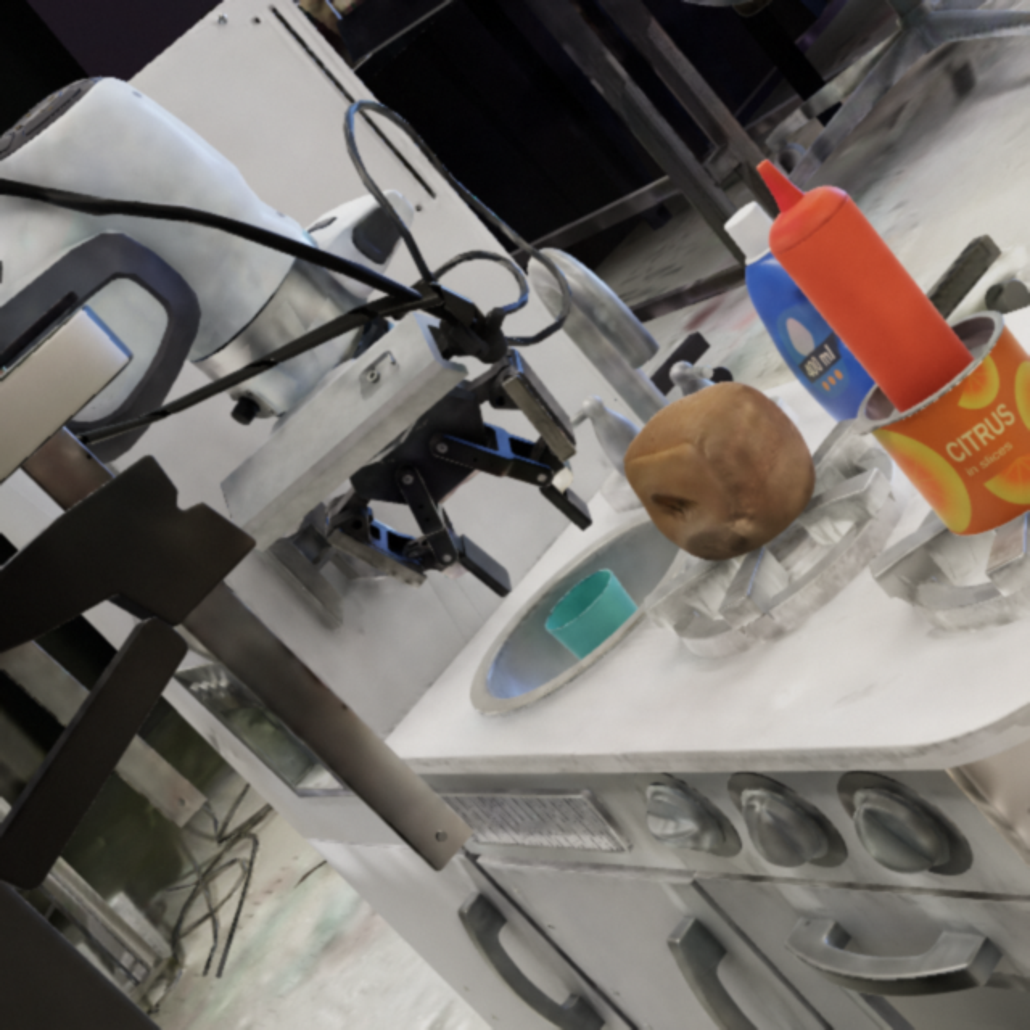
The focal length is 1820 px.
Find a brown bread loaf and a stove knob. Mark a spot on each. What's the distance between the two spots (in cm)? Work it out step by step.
Brown bread loaf: at (753, 464), depth ≈ 81.2 cm
Stove knob: at (897, 837), depth ≈ 70.6 cm
Gap across the image ≈ 15.3 cm
Depth gap = 81.2 - 70.6 = 10.6 cm
Straight-line distance = √(gap across the image² + depth gap²) = √(15.3² + 10.6²) = 18.6 cm
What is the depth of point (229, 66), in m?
1.097
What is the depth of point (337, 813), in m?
1.224
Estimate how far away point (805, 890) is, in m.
0.819
